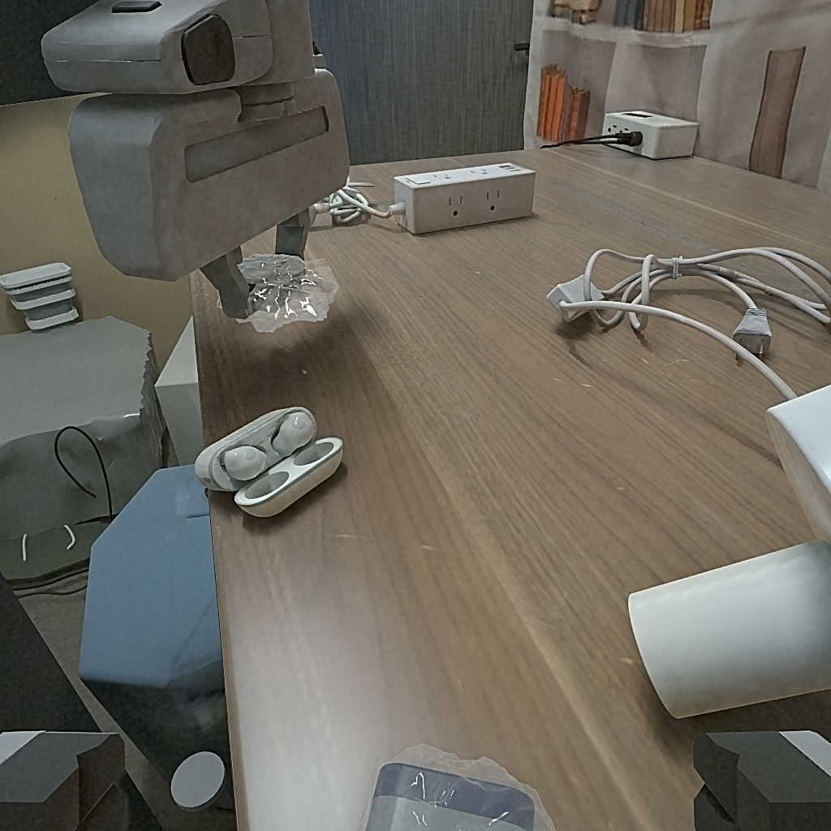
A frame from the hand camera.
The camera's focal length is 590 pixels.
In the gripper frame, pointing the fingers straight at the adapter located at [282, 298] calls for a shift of 3.0 inches left and 4.6 inches up.
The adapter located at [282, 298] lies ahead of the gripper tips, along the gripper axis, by 9.7 inches.
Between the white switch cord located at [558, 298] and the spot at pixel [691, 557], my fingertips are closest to the spot at pixel [691, 557].
